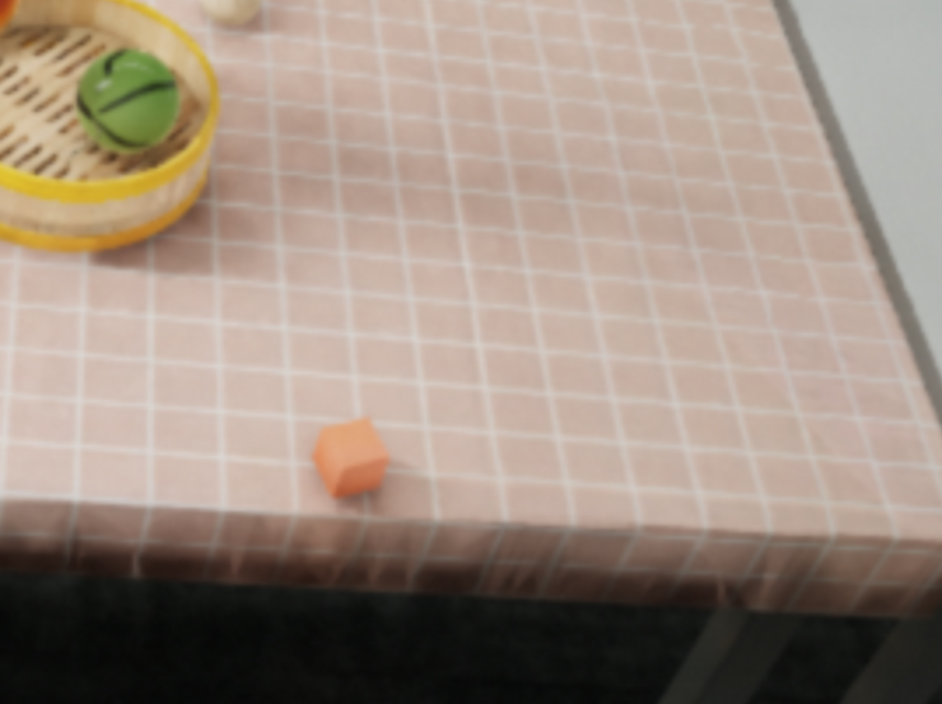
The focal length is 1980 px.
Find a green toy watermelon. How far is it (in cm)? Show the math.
Pixel: (106, 99)
Edges: (73, 101), (177, 101)
Size in pixels = 177 - 73 = 104 px
Real size ≈ 7.4 cm
Distance = focal length × real size / size in pixels = 1980 × 7.4 / 104 = 140.9 cm
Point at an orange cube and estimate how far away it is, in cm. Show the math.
Pixel: (344, 450)
Edges: (342, 424), (359, 493)
Size in pixels = √((359 - 342)² + (493 - 424)²) = 71 px
Real size ≈ 4.7 cm
Distance = focal length × real size / size in pixels = 1980 × 4.7 / 71 = 131.1 cm
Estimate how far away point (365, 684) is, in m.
2.072
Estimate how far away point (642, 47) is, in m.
1.718
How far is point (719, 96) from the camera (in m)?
1.691
